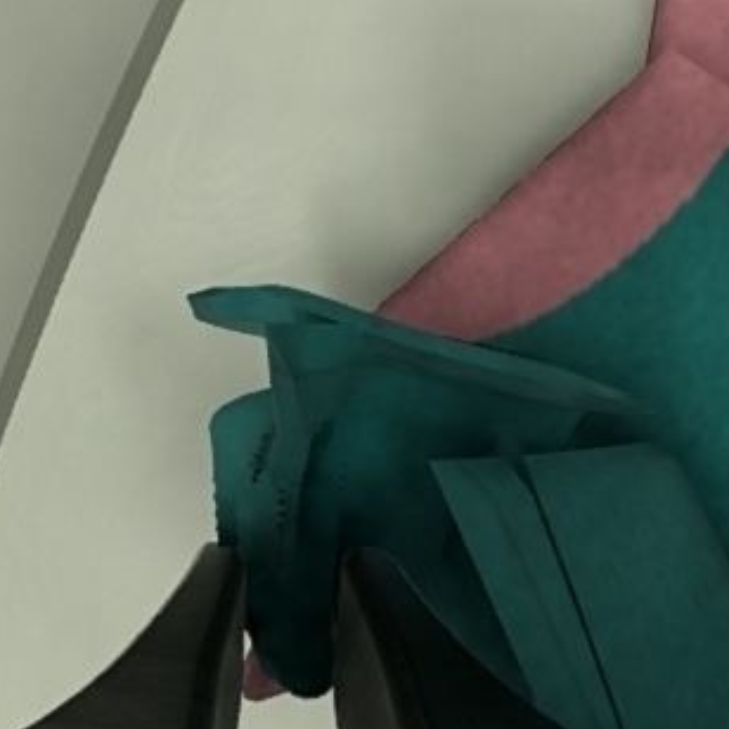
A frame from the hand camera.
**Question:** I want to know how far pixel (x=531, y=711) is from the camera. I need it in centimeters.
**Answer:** 7.9 cm

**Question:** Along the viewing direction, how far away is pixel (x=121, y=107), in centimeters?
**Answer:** 25.9 cm

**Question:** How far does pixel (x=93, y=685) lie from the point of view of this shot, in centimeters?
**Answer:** 7.7 cm

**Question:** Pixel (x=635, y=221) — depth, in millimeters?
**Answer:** 161 mm

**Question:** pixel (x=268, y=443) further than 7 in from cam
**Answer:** Nope

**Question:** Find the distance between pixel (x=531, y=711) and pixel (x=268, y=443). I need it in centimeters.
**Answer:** 4.4 cm

